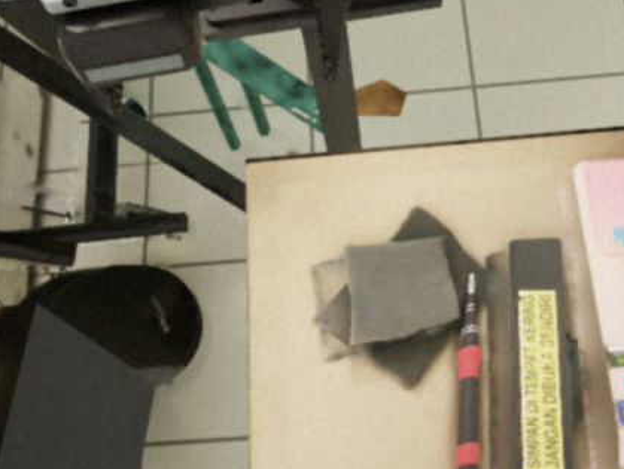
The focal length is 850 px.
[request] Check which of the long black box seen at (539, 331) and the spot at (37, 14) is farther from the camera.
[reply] long black box seen at (539, 331)
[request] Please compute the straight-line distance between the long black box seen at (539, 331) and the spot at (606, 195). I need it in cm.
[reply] 12.2
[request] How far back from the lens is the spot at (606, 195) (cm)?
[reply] 64.8
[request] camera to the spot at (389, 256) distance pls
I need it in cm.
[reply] 65.0
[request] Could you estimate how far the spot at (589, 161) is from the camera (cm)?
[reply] 66.1
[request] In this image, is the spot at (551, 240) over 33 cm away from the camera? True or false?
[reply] True
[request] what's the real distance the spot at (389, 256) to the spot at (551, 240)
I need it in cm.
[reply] 12.2
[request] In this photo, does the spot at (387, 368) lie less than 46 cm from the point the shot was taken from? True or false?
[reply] False
